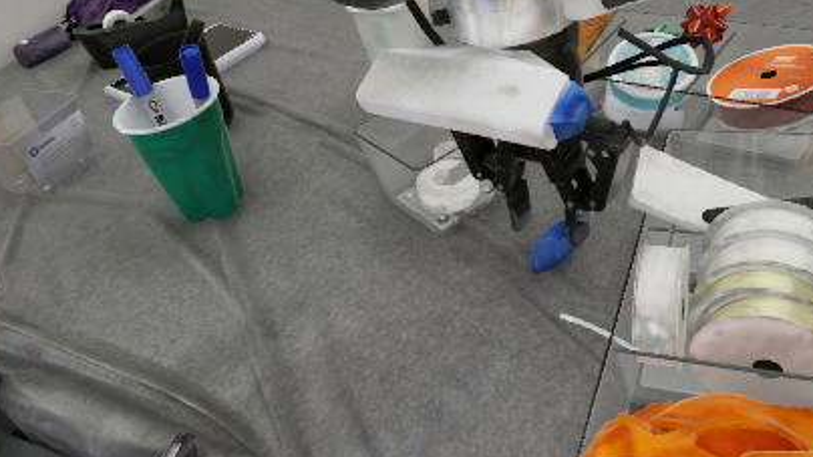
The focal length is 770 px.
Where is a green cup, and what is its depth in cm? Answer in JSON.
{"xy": [198, 139], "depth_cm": 68.1}
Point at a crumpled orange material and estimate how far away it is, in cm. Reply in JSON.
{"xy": [729, 447], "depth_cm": 42.5}
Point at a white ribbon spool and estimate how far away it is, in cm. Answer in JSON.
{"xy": [793, 252], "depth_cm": 44.6}
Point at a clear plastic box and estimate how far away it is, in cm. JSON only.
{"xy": [39, 143], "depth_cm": 82.1}
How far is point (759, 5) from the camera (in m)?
0.84
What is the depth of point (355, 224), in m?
0.69
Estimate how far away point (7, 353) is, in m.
0.63
